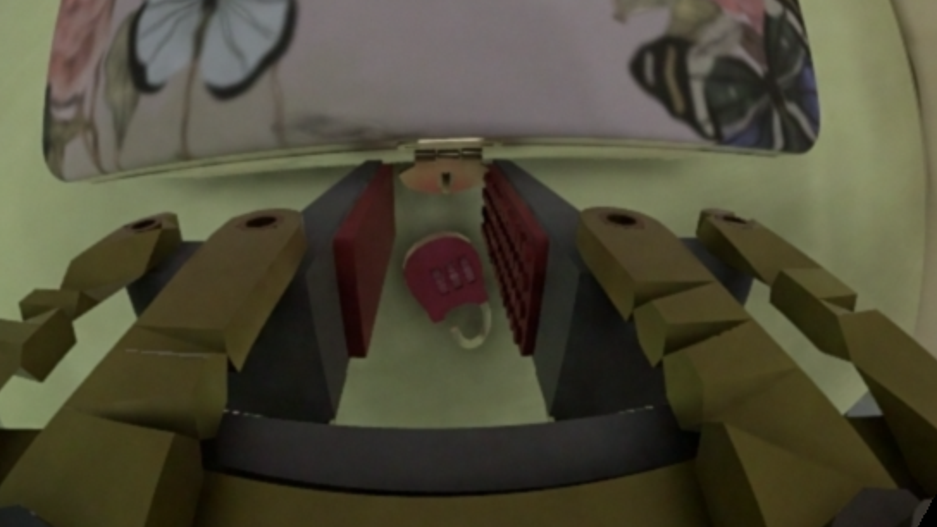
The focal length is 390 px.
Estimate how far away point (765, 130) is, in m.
0.076
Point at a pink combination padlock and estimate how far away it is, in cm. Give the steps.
Location: (429, 281)
Edges: (423, 309), (482, 271)
Span in the image = sqrt((482 - 423)^2 + (309 - 271)^2) = 70 px
Real span: about 2.8 cm
Depth = focal length * real span / span in the image = 390 * 2.8 / 70 = 15.6 cm
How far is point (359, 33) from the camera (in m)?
0.071
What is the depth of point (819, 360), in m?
0.182
